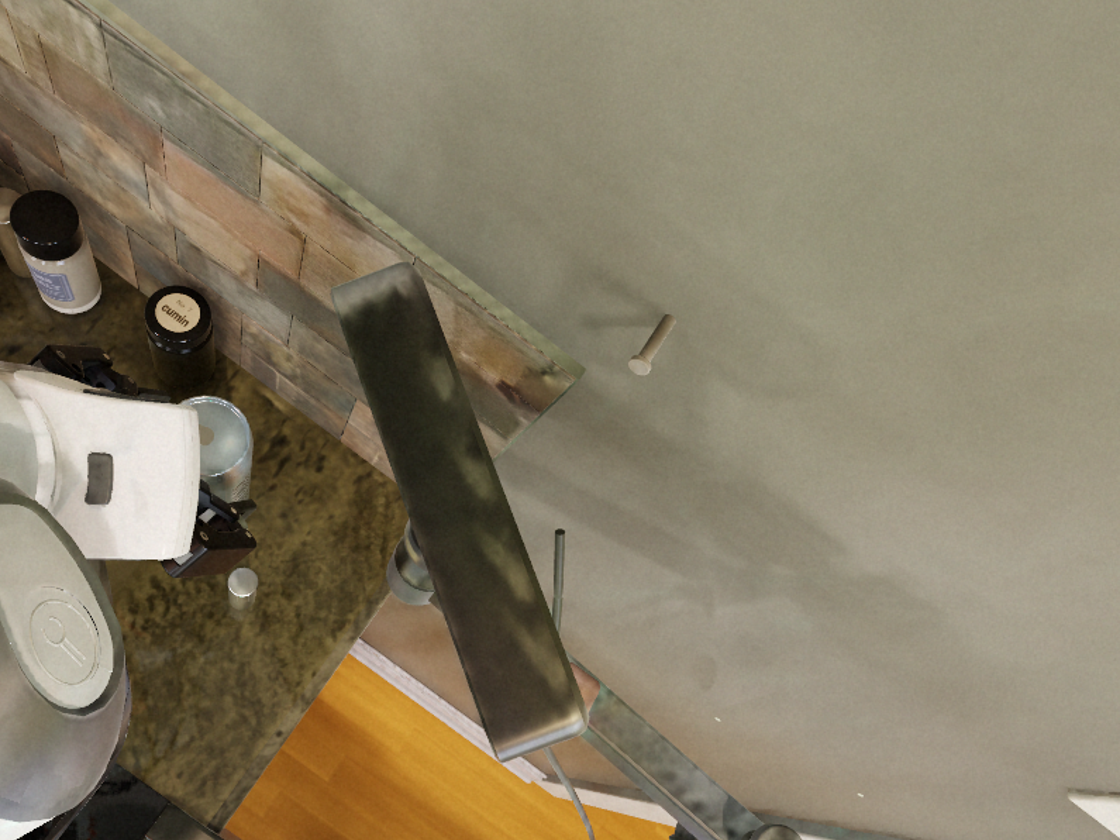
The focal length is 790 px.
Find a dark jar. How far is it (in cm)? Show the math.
Location: (175, 365)
Edge pixels: (152, 356), (215, 352)
Apparent size = √((215 − 152)² + (356 − 352)²) = 63 px
Actual size ≈ 4.7 cm
Depth = focal length × actual size / apparent size = 790 × 4.7 / 63 = 58.9 cm
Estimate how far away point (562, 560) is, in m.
0.319
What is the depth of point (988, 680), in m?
0.436
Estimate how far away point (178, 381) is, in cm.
64.1
